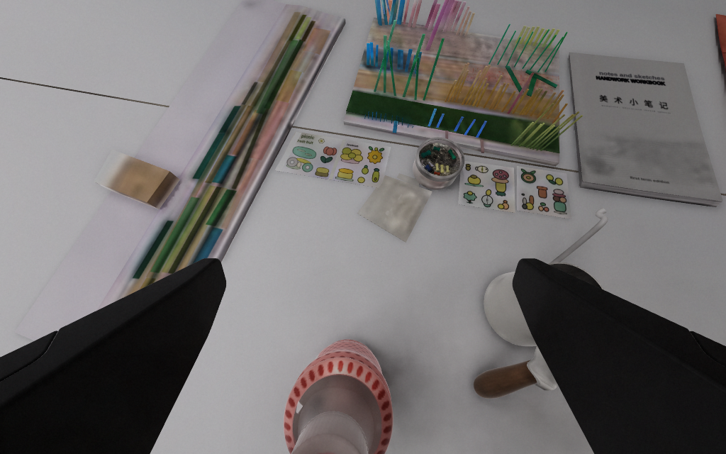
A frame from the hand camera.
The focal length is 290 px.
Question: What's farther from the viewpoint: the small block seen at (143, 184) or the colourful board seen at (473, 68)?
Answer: colourful board

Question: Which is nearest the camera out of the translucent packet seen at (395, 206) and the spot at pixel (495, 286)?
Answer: spot at pixel (495, 286)

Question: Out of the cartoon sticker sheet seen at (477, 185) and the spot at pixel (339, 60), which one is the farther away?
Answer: spot at pixel (339, 60)

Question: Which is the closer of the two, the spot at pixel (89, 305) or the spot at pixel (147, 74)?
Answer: spot at pixel (89, 305)

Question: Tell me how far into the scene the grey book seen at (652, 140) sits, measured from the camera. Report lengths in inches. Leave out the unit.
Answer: 15.7

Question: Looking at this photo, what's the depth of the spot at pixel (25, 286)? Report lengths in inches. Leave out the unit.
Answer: 13.3

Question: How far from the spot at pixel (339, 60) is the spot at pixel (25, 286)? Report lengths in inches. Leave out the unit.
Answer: 20.1

